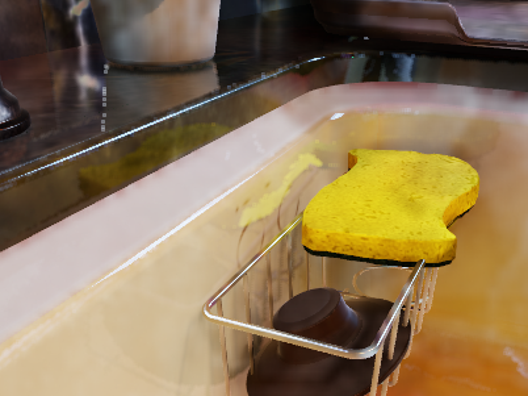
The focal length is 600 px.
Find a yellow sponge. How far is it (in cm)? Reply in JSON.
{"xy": [353, 212], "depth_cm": 29.7}
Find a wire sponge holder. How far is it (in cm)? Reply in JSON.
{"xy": [314, 344], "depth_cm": 22.0}
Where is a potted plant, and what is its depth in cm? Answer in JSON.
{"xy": [153, 5], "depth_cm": 29.6}
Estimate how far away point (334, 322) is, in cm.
26.6
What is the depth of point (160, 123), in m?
0.230
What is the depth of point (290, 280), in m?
0.317
